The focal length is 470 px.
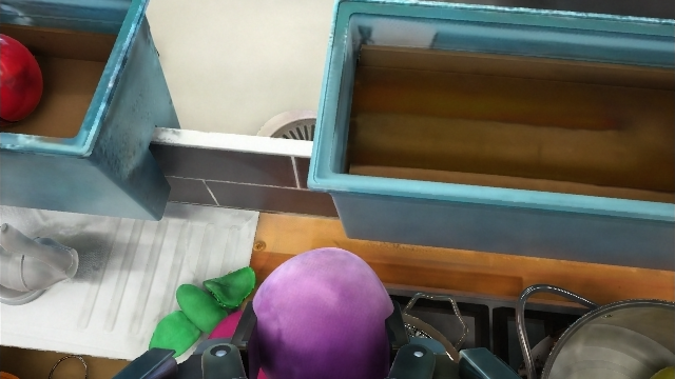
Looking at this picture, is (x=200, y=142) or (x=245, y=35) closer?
(x=200, y=142)

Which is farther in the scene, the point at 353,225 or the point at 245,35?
the point at 245,35

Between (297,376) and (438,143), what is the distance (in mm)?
125

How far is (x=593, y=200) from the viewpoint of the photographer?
18.7 centimetres

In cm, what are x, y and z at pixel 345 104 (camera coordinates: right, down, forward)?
(0.4, -4.2, 23.2)

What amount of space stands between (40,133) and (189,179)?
94mm

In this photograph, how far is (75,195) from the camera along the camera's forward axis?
0.27 metres

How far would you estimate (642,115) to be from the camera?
0.761ft

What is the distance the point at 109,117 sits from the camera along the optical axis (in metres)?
0.22

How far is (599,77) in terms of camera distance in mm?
236

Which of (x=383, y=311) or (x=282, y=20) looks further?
(x=282, y=20)

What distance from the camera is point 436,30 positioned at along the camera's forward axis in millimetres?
230

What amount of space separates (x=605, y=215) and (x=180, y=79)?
109.1 centimetres

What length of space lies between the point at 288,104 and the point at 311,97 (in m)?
0.06

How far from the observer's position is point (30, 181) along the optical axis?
251mm

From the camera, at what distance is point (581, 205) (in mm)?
186

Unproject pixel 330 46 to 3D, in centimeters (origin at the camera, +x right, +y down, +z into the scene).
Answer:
(-0.3, -6.6, 21.5)
